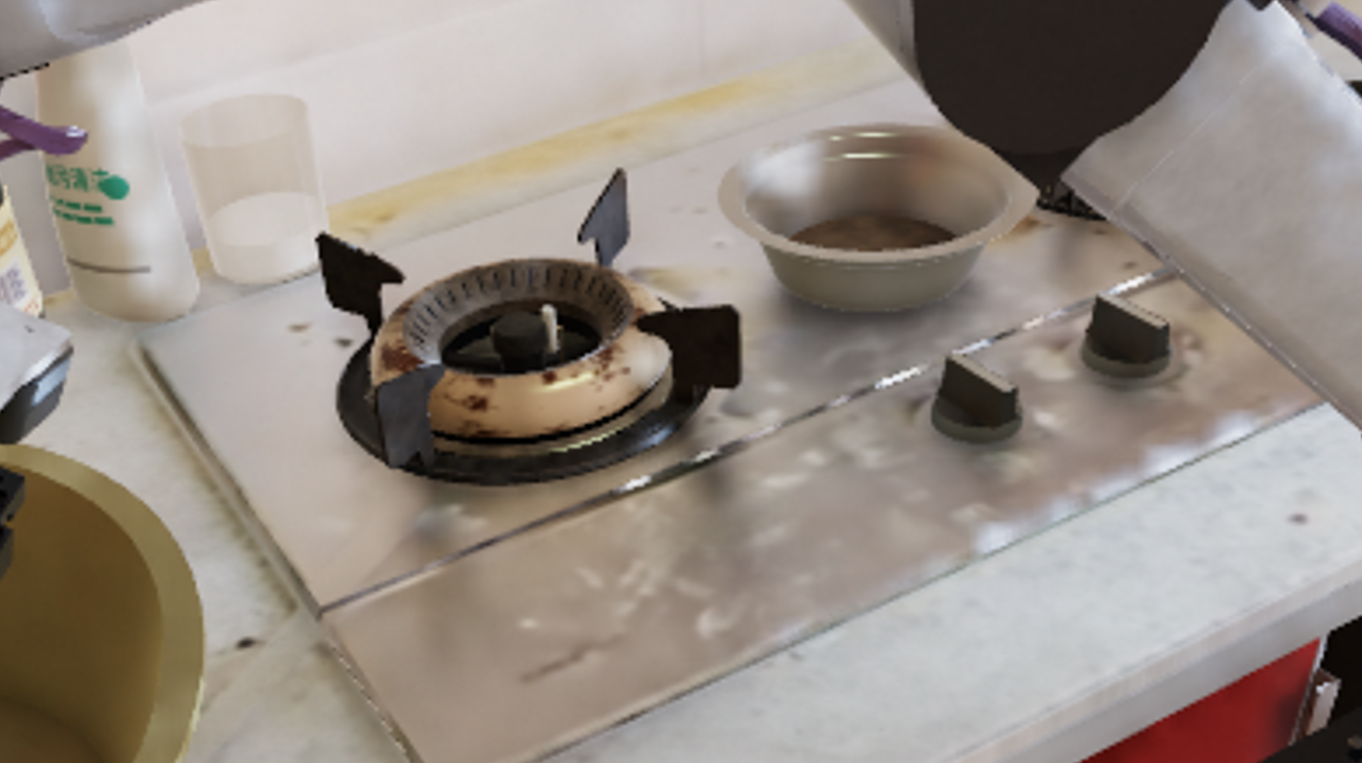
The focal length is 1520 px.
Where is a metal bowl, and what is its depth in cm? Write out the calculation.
Position in the image: (957, 197)
Endpoints: (724, 217), (1025, 217)
Apparent span = 1025 − 724 = 301 px
True span ≈ 14.7 cm
Distance = focal length × true span ÷ apparent span = 1520 × 14.7 ÷ 301 = 74.2 cm
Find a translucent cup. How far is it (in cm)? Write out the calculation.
Position in the image: (243, 176)
Endpoints: (196, 204), (318, 173)
Apparent span = √((318 − 196)² + (204 − 173)²) = 126 px
True span ≈ 7.2 cm
Distance = focal length × true span ÷ apparent span = 1520 × 7.2 ÷ 126 = 86.9 cm
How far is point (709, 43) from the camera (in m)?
1.05
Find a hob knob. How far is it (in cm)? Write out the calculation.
Position in the image: (1146, 344)
Endpoints: (1085, 326), (1172, 355)
Apparent span = √((1172 − 1085)² + (355 − 326)²) = 92 px
True span ≈ 4.3 cm
Distance = focal length × true span ÷ apparent span = 1520 × 4.3 ÷ 92 = 71.0 cm
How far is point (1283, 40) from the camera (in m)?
0.32
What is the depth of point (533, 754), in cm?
56.6
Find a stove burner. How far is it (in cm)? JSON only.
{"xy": [509, 400], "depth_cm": 69.8}
